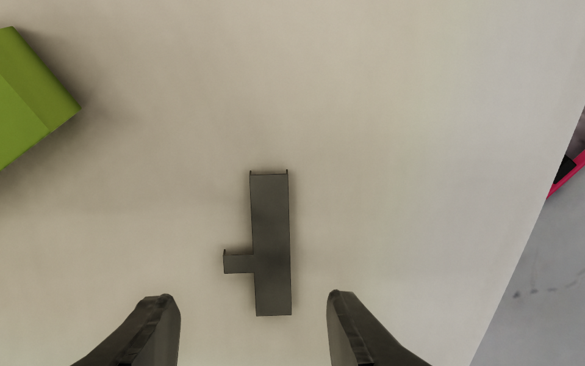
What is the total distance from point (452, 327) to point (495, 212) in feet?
0.128

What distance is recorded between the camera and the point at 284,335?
19.0cm

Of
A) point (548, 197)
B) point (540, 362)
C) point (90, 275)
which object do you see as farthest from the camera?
point (548, 197)

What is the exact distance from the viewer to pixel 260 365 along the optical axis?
0.193 m

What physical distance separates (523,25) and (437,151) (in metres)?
0.039

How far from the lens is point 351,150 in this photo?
0.563 ft

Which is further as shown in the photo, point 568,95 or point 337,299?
point 568,95

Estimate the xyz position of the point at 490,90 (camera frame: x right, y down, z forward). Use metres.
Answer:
(0.053, -0.025, 0.168)

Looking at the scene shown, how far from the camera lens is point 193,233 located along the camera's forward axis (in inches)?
7.01

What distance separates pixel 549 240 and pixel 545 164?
191 mm

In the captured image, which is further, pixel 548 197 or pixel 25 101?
pixel 548 197

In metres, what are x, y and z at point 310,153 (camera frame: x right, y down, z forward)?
(0.005, -0.008, 0.172)

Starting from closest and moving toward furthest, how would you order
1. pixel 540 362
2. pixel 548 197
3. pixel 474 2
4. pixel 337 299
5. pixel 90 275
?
1. pixel 337 299
2. pixel 474 2
3. pixel 90 275
4. pixel 540 362
5. pixel 548 197

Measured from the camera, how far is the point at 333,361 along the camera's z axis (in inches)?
5.56

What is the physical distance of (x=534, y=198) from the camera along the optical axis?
0.589ft

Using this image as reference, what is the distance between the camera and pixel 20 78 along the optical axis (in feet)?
0.472

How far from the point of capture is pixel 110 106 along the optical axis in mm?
165

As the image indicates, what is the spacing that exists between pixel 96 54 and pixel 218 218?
5.5cm

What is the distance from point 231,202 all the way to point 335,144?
34mm

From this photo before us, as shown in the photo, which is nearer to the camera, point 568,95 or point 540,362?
point 568,95

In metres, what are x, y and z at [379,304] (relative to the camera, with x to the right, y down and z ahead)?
(0.026, 0.037, 0.188)

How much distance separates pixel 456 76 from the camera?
0.166 meters

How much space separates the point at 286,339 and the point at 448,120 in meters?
0.082
